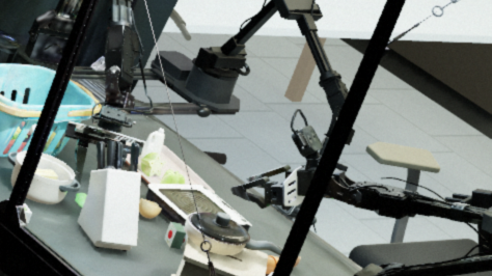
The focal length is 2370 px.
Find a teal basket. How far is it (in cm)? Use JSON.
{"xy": [21, 77], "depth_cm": 468.0}
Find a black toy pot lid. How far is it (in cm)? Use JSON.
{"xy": [211, 224], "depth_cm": 418.3}
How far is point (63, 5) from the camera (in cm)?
477.0
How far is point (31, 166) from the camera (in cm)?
421.9
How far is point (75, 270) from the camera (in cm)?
414.5
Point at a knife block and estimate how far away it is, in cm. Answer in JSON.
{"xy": [118, 211], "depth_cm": 430.5}
